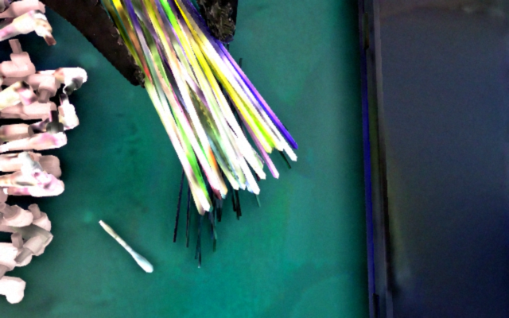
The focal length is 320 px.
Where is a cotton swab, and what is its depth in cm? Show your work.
Location: (106, 228)
Edge pixels: (100, 220), (152, 271)
Size in pixels = sqrt((152 - 100)^2 + (271 - 220)^2) = 73 px
Actual size ≈ 4.0 cm
Distance from the camera = focal length * actual size / size in pixels = 320 * 4.0 / 73 = 17.5 cm
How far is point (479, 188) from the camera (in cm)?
17.6
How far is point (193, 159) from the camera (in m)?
0.118
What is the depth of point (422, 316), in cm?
16.5
